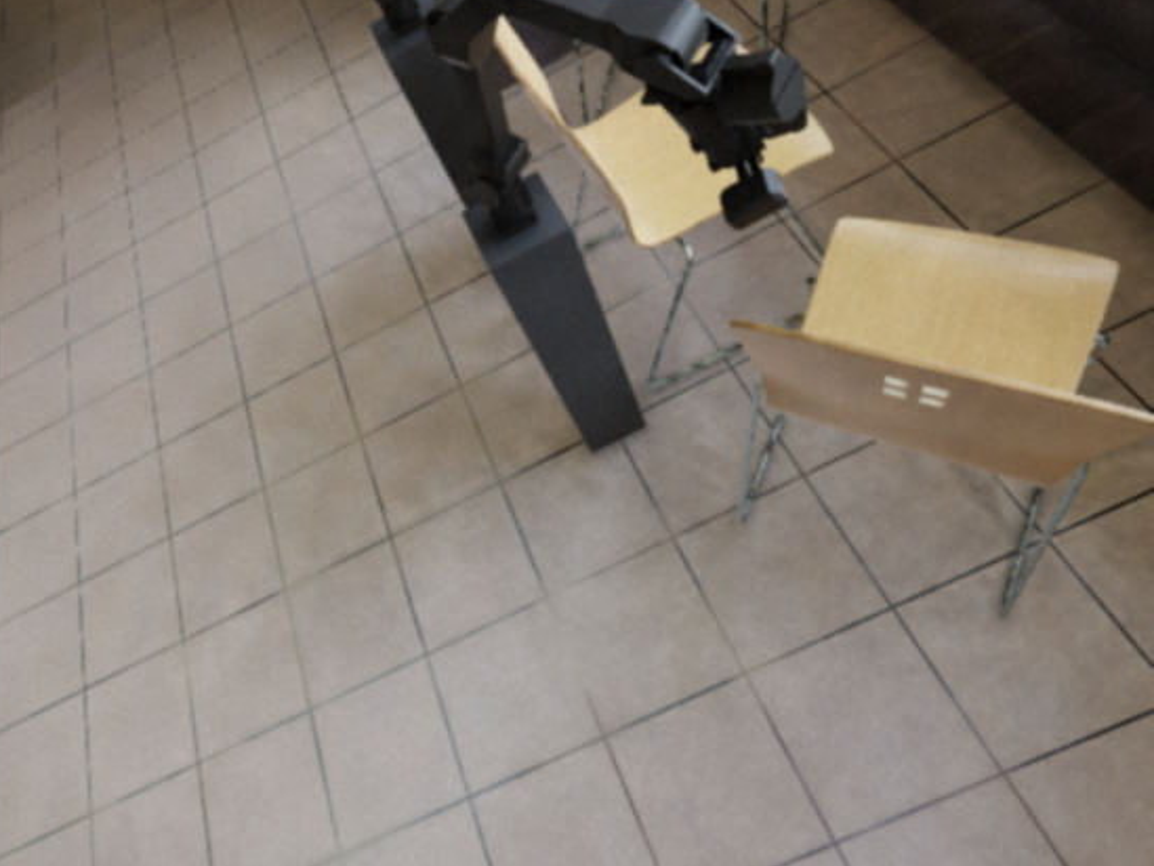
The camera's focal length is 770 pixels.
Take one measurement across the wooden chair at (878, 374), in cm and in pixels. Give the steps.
Real size ≈ 44.4 cm
Edges: (731, 321), (1099, 455)
Size in the image = √((1099 - 731)² + (455 - 321)²) = 392 px
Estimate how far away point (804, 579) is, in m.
1.521
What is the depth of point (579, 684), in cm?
157.4
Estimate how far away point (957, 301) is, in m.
1.203
